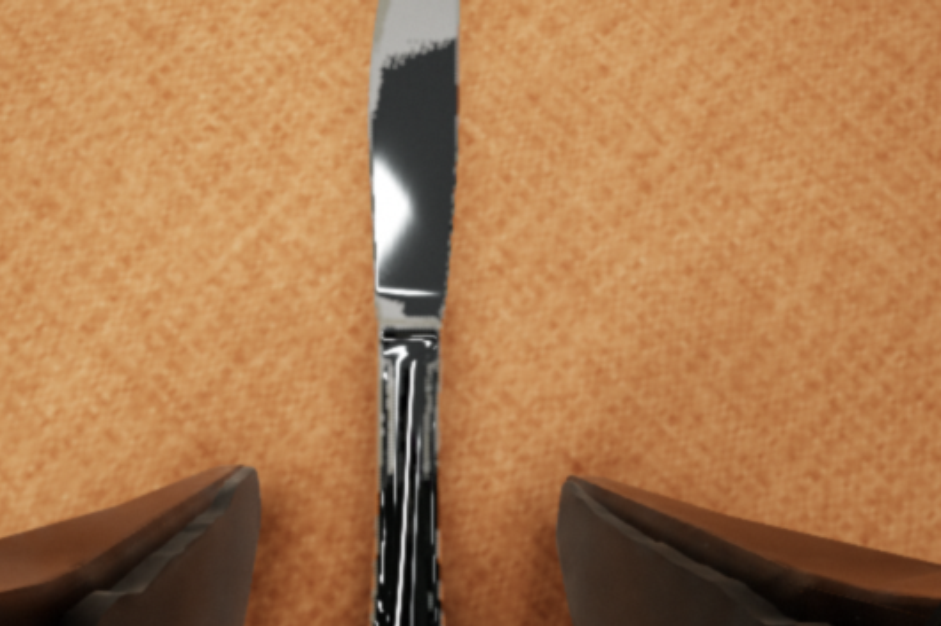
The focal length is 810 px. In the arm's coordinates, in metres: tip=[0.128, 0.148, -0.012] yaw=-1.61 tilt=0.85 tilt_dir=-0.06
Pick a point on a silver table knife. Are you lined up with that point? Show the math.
Silver table knife: at (398, 112)
Going straight down, the gripper lands at: (404, 459)
Offset right in the image: about 0.000 m
Offset up in the image: about 0.061 m
Image right, in the arm's axes = (cos(yaw), sin(yaw)) = (cos(-1.61), sin(-1.61)) = (-0.039, -0.999)
Image up, in the arm's axes = (-sin(yaw), cos(yaw)) = (0.999, -0.039)
Move = offset right * image right + offset up * image up = 0.000 * (-0.039, -0.999) + 0.061 * (0.999, -0.039) = (0.061, -0.002) m
Goal = tip + move = (0.128, 0.148) + (0.061, -0.002) = (0.189, 0.146) m
Distance to move = sqrt(0.061^2 + (-0.002)^2) = 0.061 m
Lined up (within 0.02 m)? 0.061 >= 0.02, so no
